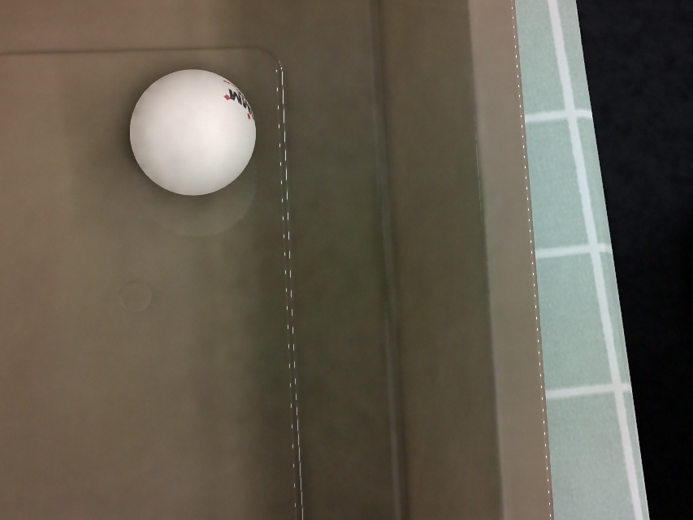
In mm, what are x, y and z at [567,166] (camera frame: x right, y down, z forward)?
(73, -31, 843)

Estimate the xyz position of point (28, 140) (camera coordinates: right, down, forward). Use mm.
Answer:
(-104, -39, 833)

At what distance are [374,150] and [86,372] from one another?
0.12 meters

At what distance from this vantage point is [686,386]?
1.58m

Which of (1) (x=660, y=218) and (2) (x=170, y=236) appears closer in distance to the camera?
(2) (x=170, y=236)

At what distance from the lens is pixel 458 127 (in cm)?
76.4

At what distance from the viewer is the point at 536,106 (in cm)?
85.0

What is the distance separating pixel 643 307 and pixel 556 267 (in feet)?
2.56

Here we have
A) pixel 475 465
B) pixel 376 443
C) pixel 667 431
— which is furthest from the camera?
pixel 667 431

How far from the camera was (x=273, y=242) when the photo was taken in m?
0.82

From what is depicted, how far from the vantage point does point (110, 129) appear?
0.84 m

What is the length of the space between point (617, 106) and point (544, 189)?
81.7 centimetres

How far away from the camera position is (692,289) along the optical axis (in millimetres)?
1607

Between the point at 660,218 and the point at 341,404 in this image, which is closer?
the point at 341,404

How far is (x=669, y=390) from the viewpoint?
158.3 cm

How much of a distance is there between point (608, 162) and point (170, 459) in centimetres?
87.2

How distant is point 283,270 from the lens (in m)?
0.82
